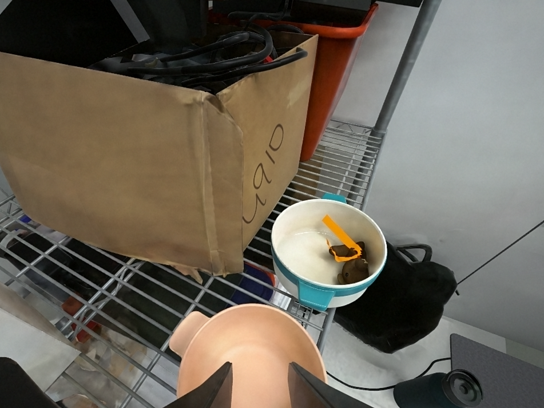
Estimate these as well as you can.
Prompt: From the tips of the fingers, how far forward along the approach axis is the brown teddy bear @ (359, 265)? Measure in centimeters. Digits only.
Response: 16

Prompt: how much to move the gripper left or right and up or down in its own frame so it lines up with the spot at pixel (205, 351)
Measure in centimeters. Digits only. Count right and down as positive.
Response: (-5, +10)

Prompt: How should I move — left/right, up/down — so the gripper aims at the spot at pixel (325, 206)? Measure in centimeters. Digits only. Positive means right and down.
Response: (+9, +0)

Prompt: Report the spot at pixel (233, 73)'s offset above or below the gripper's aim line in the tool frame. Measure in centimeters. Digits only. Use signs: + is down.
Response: -14

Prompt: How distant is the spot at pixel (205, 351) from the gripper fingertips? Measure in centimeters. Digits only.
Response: 15

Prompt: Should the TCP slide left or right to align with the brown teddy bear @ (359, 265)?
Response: right

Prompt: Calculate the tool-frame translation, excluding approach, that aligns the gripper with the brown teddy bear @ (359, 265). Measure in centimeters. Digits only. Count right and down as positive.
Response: (+12, +5)

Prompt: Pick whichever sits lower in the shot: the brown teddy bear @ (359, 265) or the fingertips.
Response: the fingertips

